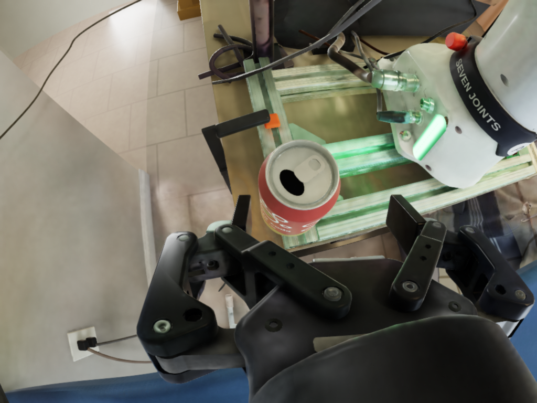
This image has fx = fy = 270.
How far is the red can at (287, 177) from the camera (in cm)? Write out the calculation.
Physical size ≈ 6.0 cm
Opposite edges: (268, 156), (323, 216)
Apparent size = √((323 - 268)² + (216 - 156)²) = 81 px
Depth = focal length × physical size / apparent size = 270 × 6.0 / 81 = 20.0 cm
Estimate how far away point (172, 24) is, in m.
1.47
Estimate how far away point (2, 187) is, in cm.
36.3
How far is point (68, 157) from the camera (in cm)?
61.5
